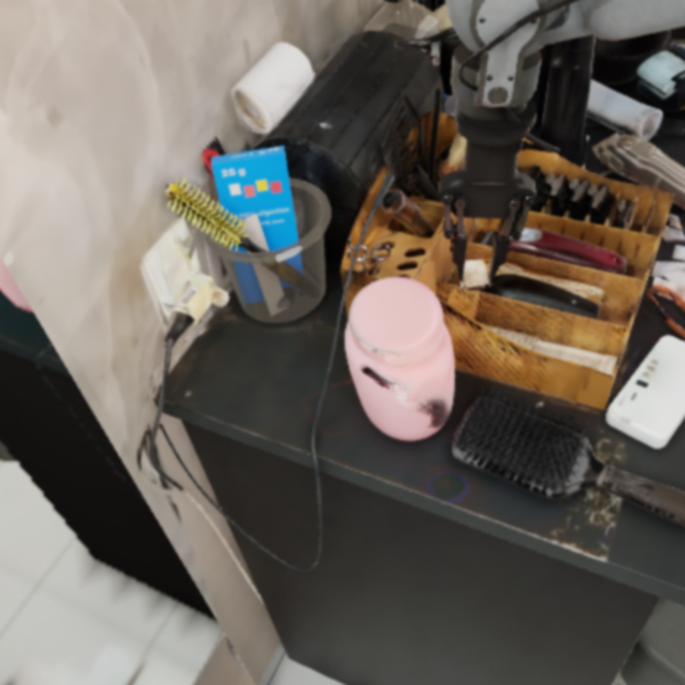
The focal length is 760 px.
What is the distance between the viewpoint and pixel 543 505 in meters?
0.772

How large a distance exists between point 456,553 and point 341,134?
0.523 m

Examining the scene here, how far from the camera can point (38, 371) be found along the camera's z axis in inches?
27.53

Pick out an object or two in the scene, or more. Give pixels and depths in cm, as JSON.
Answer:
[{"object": "pink jar", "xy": [404, 398], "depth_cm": 75.5}, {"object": "silver hair clipper", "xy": [634, 159], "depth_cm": 105.2}, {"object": "black paddle brush", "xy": [514, 440], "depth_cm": 79.9}]

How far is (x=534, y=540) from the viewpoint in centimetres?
75.8

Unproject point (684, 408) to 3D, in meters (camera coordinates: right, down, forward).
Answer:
(0.359, 0.070, 0.806)

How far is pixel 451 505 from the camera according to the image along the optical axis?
30.78 inches

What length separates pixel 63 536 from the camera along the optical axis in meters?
0.798

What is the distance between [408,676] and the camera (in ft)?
4.483

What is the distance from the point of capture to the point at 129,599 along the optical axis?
3.134 feet

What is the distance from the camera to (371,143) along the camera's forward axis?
94.2cm

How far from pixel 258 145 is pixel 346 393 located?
0.325 meters

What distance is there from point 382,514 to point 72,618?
1.247 feet

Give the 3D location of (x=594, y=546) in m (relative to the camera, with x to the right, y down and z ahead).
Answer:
(0.245, 0.198, 0.737)

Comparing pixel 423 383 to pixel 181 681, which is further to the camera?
pixel 181 681

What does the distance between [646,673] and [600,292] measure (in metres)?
0.879

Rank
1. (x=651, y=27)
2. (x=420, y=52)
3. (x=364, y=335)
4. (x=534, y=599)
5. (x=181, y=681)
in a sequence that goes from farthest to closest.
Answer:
1. (x=181, y=681)
2. (x=420, y=52)
3. (x=534, y=599)
4. (x=364, y=335)
5. (x=651, y=27)

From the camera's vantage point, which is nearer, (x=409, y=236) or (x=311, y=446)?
(x=311, y=446)
